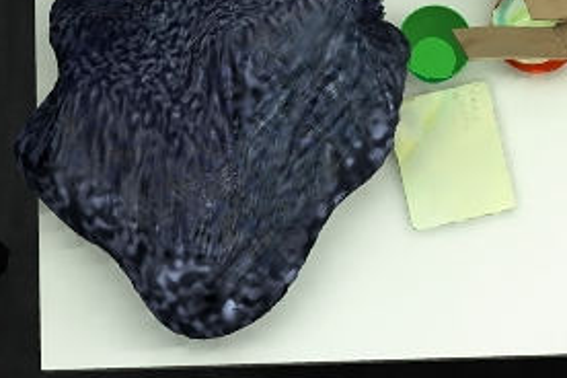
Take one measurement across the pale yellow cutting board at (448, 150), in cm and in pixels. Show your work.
True size ≈ 13.8 cm
Opposite edges: (435, 92), (465, 219)
Apparent size = √((465 - 435)² + (219 - 92)²) = 130 px
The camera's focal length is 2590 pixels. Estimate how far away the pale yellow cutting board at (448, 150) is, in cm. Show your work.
Depth = focal length · true size / apparent size = 2590 · 13.8 / 130 = 274.9 cm
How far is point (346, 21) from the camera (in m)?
2.553
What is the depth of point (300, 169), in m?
2.569
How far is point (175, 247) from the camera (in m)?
2.550
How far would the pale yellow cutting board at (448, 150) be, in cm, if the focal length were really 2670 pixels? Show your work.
Depth = focal length · true size / apparent size = 2670 · 13.8 / 130 = 283.4 cm
